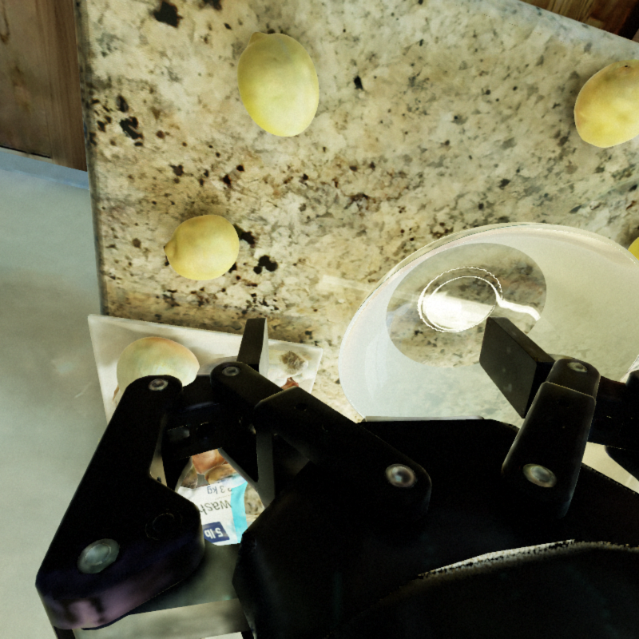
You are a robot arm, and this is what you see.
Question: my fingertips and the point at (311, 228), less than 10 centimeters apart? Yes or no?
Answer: no

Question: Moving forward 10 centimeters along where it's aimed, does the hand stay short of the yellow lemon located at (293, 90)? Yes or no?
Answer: yes

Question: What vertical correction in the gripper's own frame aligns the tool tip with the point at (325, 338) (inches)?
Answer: down: 6.2 inches

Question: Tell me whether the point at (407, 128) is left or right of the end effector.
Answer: right

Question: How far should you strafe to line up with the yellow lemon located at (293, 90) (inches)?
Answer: left: 1.3 inches

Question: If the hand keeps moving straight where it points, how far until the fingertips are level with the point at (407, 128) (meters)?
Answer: 0.239 meters

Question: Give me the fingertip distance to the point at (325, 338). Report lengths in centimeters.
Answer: 34.4 centimeters

